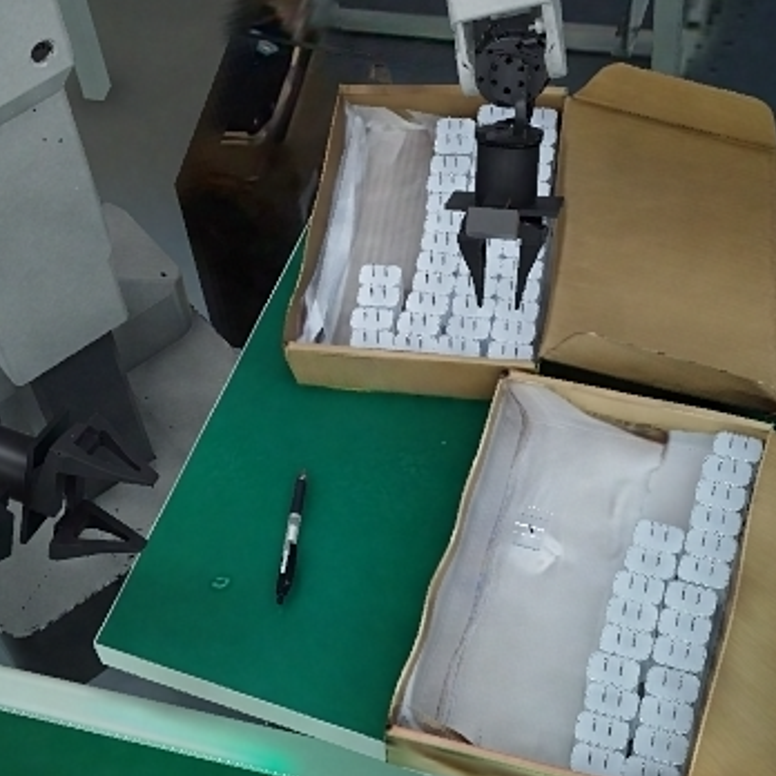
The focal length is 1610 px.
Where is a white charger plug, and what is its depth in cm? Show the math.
Position in the image: (679, 681)
Endpoints: (646, 677), (697, 694)
Apparent span = √((697 - 646)² + (694 - 677)²) = 54 px
Physical span ≈ 4.2 cm
Depth = focal length × physical span / apparent span = 1610 × 4.2 / 54 = 125.2 cm
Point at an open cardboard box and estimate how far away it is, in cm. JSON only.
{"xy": [768, 235], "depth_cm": 165.3}
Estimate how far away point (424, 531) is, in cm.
150.5
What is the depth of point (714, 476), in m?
1.44
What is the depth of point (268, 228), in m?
2.35
